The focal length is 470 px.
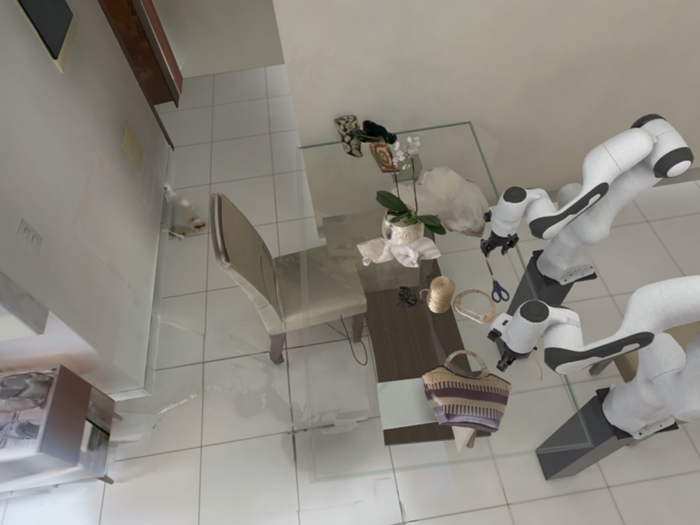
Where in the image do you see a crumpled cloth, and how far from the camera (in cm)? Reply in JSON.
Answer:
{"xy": [379, 255], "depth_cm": 202.3}

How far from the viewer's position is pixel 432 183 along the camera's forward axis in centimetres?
215.7

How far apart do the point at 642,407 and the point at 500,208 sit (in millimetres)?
745

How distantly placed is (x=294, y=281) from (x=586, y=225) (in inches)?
53.57

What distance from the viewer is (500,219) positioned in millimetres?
1580

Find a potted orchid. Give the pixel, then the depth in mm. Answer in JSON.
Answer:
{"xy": [398, 217], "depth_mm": 1899}

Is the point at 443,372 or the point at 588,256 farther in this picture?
the point at 588,256

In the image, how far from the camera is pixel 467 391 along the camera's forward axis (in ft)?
5.199

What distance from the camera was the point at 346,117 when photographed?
7.723ft

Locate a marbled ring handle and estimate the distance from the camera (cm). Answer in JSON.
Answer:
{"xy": [459, 305], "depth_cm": 189.2}

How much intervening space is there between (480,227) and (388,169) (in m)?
0.539

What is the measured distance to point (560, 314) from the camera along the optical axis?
4.110ft

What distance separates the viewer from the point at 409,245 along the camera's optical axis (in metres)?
2.002

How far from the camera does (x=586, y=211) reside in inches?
63.66

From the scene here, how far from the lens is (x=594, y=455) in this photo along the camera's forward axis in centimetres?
185.7

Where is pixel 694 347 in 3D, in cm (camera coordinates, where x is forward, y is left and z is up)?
(122.8, -89.6, -22.2)

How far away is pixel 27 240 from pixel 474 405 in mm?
1710

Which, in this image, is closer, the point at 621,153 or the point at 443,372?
the point at 621,153

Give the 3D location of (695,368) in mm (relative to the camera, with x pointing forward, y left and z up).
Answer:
(1226, -898, -276)

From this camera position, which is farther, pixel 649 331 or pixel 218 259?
pixel 218 259

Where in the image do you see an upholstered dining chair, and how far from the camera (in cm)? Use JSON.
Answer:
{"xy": [245, 251], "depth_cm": 209.1}
